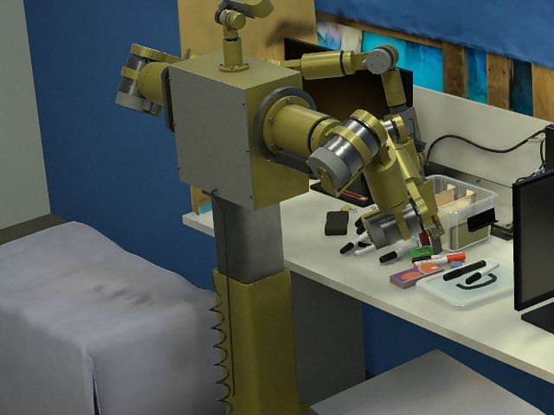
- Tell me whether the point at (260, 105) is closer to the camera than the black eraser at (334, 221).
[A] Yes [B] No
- [A] Yes
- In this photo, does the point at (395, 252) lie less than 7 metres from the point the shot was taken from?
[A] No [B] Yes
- [B] Yes
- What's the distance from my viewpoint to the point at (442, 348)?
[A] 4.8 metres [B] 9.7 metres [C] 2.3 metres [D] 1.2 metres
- [A] 4.8 metres
